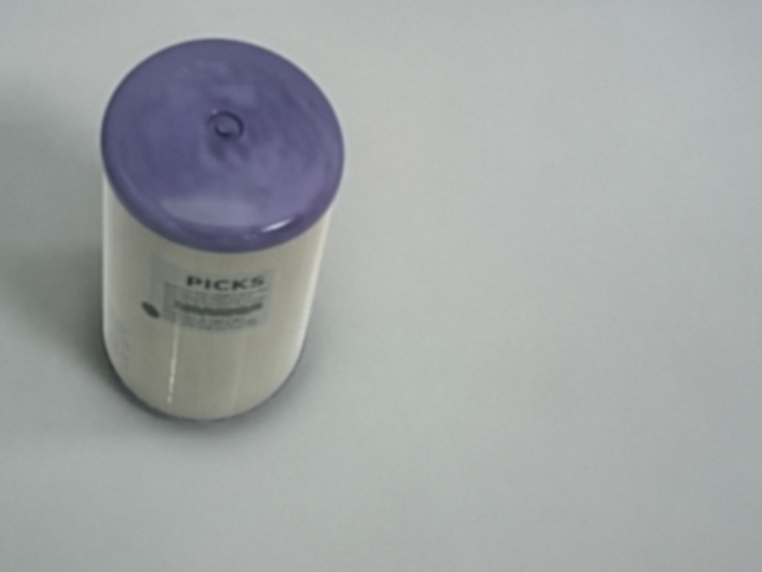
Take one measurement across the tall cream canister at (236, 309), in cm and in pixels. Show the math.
Actual size ~ 5.9 cm
Edge pixels: (104, 292), (308, 319)
Size in the image = sqrt((308 - 104)**2 + (319 - 292)**2) = 206 px
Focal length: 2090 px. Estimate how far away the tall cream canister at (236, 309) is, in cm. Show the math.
Depth = focal length * actual size / size in the image = 2090 * 5.9 / 206 = 59.9 cm
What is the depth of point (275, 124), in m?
0.553
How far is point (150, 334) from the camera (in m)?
0.594
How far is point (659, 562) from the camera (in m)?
0.618
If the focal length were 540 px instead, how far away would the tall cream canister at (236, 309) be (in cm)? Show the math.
Depth = focal length * actual size / size in the image = 540 * 5.9 / 206 = 15.5 cm
